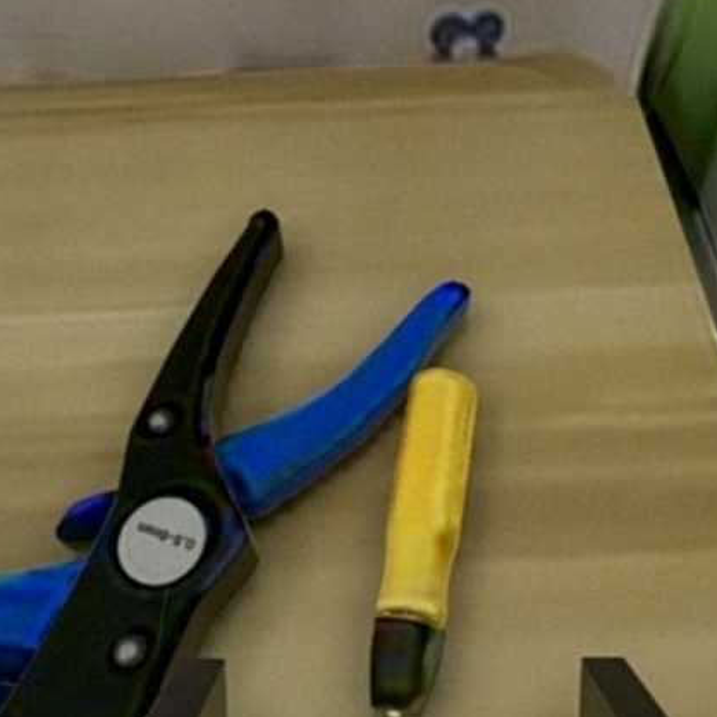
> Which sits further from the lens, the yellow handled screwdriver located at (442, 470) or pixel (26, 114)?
pixel (26, 114)
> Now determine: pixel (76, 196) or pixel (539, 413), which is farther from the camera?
pixel (76, 196)
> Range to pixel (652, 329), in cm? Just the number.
23.5
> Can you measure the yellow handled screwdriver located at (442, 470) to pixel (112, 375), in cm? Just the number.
10.8
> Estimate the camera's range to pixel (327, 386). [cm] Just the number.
22.8
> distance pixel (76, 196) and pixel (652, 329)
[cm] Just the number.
20.6
